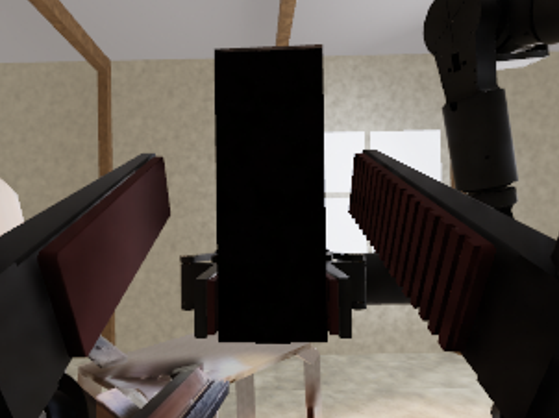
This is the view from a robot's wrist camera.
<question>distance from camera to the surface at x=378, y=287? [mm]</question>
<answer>441</answer>
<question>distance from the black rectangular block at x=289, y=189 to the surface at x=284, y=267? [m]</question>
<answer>0.032</answer>
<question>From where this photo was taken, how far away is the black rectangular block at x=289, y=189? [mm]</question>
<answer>143</answer>
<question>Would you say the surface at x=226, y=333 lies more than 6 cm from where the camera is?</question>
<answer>Yes.</answer>
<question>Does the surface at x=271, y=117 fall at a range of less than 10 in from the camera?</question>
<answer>Yes.</answer>
